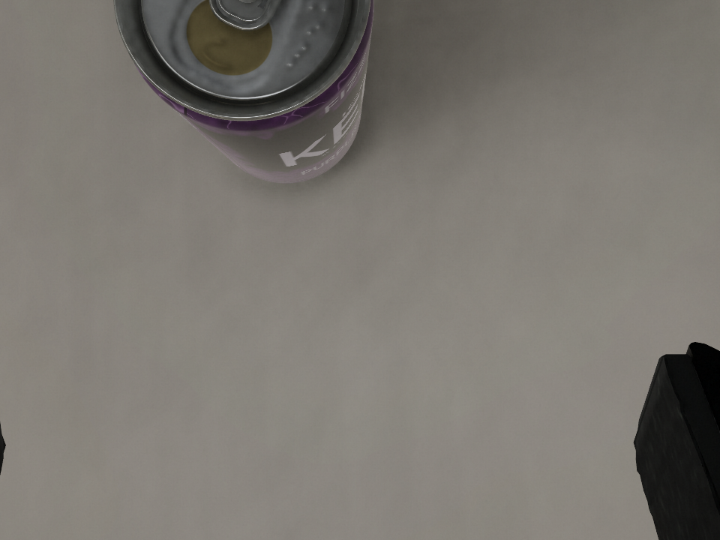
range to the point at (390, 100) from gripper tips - 222 millimetres
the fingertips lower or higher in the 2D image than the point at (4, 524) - higher
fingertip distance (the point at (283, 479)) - 216 millimetres
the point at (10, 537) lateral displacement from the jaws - 120 millimetres to the left
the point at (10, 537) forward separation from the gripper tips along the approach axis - 98 millimetres
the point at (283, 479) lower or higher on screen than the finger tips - lower
